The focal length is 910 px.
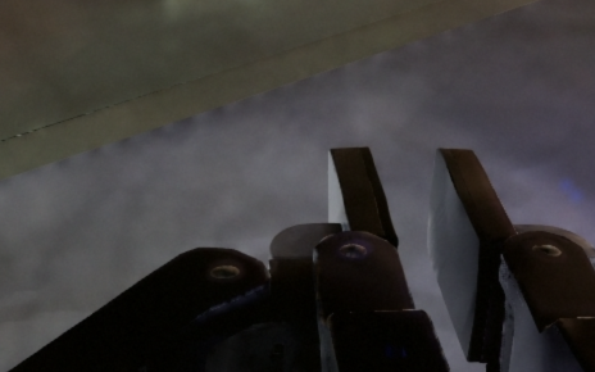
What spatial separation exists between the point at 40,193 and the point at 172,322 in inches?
6.21

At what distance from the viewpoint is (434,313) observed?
8.08 inches

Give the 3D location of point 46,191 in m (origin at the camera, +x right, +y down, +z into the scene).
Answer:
(-0.071, 0.002, 0.256)

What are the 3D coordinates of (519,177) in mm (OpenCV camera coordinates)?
(60, -2, 246)

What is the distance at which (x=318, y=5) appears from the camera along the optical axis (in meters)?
0.717

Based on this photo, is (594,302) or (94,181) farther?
(94,181)

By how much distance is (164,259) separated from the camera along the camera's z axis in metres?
0.227

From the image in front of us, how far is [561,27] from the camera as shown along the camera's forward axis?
0.317 metres

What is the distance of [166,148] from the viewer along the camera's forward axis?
271 mm

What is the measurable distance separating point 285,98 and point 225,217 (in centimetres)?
6.4

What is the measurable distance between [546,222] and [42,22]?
0.587m

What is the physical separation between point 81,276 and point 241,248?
0.040 m

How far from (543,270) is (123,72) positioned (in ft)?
1.816

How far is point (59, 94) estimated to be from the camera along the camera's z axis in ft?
2.054

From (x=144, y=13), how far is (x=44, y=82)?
0.124 metres

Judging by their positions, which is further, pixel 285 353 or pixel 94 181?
pixel 94 181

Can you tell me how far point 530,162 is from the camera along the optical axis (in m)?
0.251

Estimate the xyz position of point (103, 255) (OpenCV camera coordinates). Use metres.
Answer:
(-0.049, 0.018, 0.230)

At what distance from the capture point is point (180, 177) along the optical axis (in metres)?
0.257

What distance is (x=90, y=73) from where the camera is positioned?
649mm
